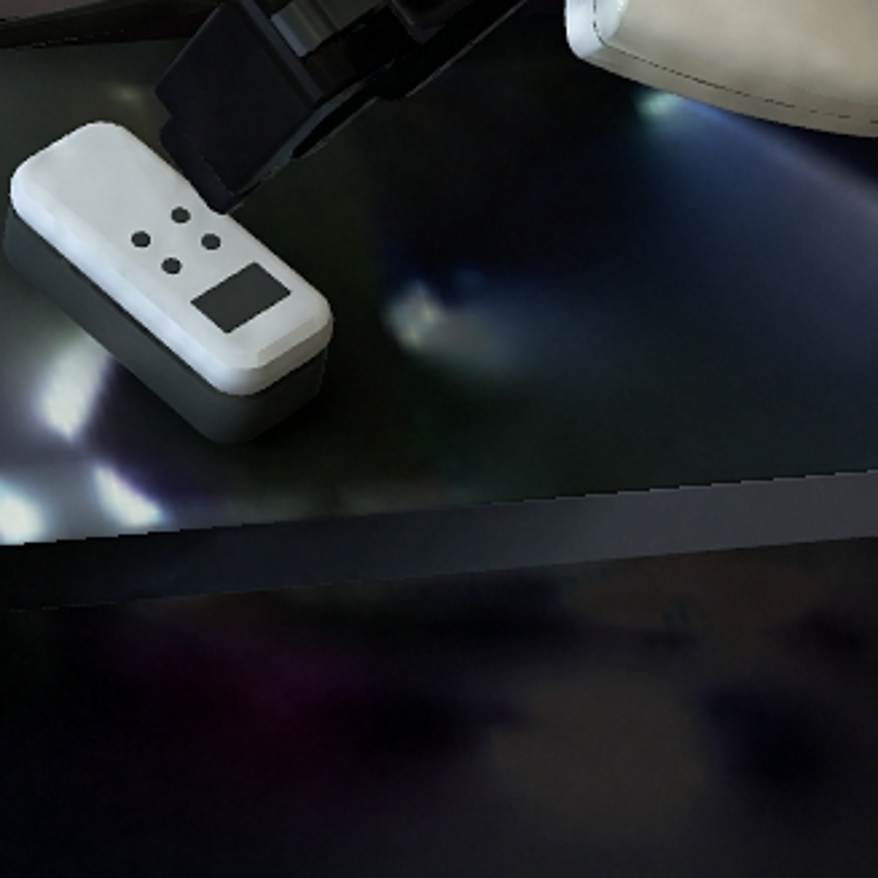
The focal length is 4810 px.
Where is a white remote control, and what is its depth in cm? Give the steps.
Location: (216, 296)
Edges: (28, 158), (305, 403)
Apparent size = √((305 − 28)² + (403 − 158)²) = 370 px
Physical size ≈ 8.3 cm
Distance = focal length × physical size / apparent size = 4810 × 8.3 / 370 = 107.9 cm
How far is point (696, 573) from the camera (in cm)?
158.2
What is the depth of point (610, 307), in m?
1.097
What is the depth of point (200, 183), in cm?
96.8
